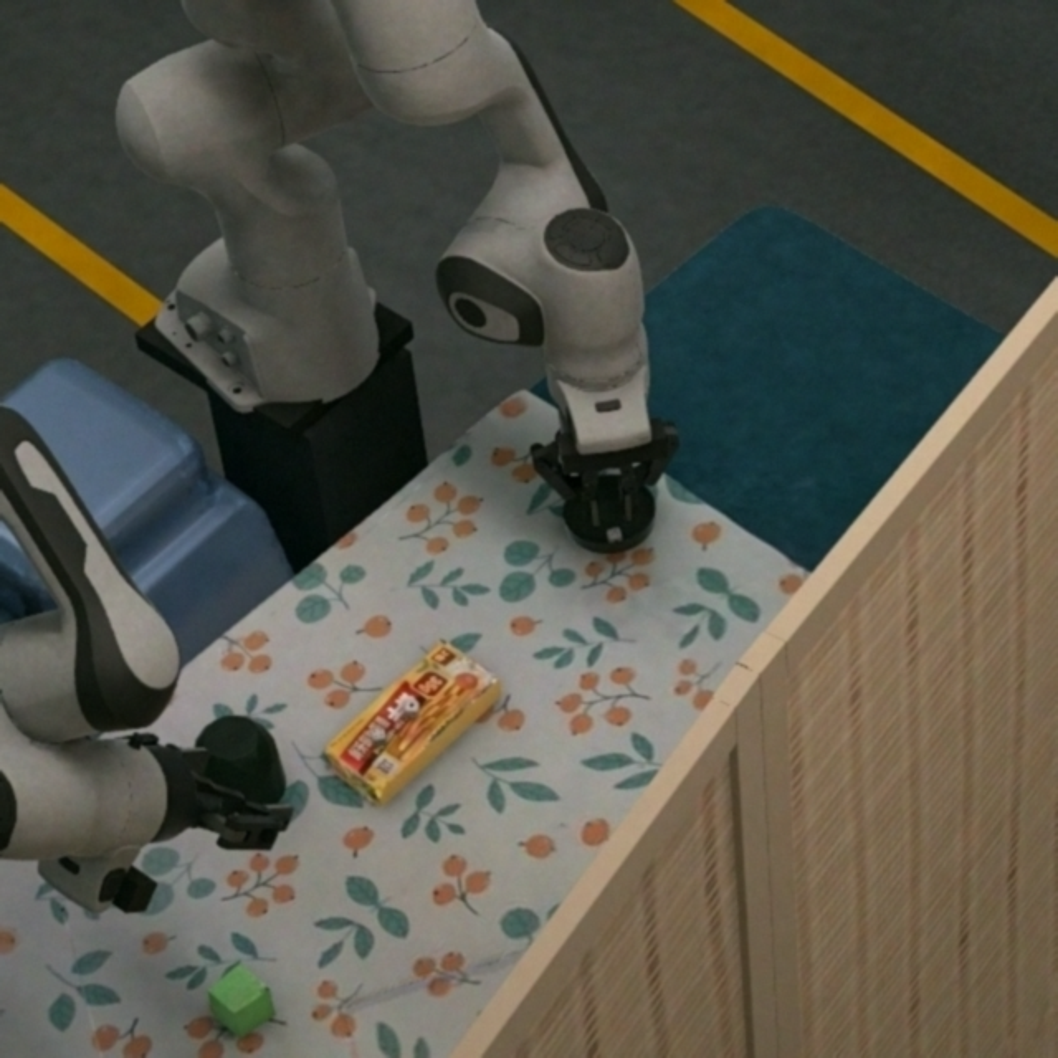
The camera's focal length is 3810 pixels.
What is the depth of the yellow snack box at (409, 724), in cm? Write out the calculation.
True size ≈ 15.8 cm
Opposite edges: (347, 782), (476, 663)
Apparent size = √((476 - 347)² + (782 - 663)²) = 176 px
Depth = focal length × true size / apparent size = 3810 × 15.8 / 176 = 342.0 cm
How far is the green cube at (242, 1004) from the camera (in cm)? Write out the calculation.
True size ≈ 4.9 cm
Opposite edges: (221, 978), (259, 1024)
Apparent size = √((259 - 221)² + (1024 - 978)²) = 60 px
Depth = focal length × true size / apparent size = 3810 × 4.9 / 60 = 311.1 cm
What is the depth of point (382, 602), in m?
3.399
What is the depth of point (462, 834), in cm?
322.5
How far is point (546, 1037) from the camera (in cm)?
203.9
